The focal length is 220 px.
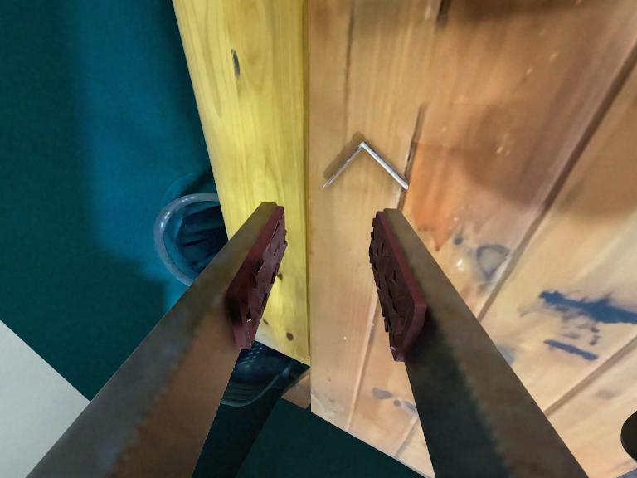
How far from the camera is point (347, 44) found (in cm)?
19.8

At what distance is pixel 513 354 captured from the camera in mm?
269

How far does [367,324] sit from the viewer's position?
1.167 feet

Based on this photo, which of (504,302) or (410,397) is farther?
(410,397)

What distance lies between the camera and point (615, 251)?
0.609 ft

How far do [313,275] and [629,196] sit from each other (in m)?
0.322

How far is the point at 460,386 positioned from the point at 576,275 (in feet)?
0.935

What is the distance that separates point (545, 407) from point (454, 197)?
0.311m

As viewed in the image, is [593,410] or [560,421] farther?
[560,421]

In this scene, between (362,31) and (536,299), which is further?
(536,299)

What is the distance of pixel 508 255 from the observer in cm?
22.1

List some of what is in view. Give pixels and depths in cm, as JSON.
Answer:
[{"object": "silver angle bracket", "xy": [381, 158], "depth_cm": 21.9}]

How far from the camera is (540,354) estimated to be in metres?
0.255

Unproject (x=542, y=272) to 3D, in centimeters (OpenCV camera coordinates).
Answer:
(21.8, 3.3, 21.6)

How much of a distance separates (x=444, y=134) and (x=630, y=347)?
0.273 metres

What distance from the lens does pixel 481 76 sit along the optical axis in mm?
172

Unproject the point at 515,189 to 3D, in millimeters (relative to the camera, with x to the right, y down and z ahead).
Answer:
(174, -43, 195)

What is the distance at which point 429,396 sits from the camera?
0.034 metres
